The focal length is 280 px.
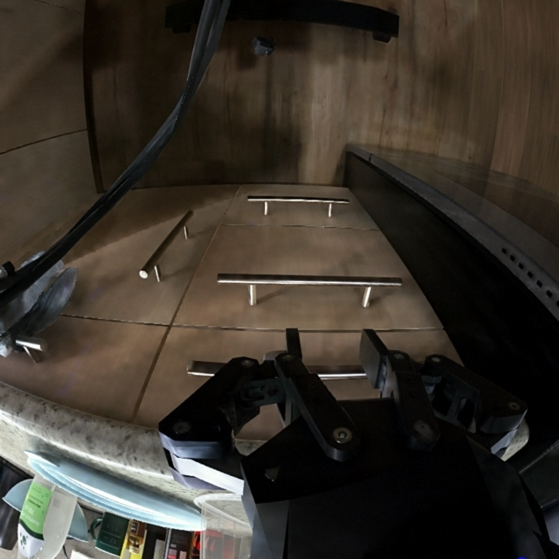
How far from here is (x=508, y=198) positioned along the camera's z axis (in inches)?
13.59

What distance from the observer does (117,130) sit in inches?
29.86

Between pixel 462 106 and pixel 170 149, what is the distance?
3.268ft

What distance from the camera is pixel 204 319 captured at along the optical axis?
29.4 centimetres

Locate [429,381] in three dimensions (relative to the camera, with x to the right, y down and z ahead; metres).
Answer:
(0.072, 0.049, 0.116)

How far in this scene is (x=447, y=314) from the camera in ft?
0.94

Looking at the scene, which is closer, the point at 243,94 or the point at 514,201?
the point at 514,201

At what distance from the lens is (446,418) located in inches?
4.14

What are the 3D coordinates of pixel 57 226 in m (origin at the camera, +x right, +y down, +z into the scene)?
(-0.561, -0.135, 0.548)

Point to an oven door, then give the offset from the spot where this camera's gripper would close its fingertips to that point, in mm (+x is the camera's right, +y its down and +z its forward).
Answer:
(499, 213), offset (231, -118, 85)

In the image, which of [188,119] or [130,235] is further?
[188,119]

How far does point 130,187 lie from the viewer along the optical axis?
12.6 centimetres

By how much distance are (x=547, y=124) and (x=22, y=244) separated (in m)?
1.80

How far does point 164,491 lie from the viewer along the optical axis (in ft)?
0.51

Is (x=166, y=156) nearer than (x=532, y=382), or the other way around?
(x=532, y=382)

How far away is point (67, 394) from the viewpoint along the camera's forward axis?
195mm

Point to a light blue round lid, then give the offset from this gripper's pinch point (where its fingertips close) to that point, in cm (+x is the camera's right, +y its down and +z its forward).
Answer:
[113, 489], offset (-14.9, 11.0, -3.6)

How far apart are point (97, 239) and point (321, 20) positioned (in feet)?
2.55

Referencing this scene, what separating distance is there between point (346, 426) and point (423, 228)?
347mm

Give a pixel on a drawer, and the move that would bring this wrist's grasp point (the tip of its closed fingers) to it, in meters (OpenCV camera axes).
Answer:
(330, 209), offset (0.072, -0.181, 0.384)
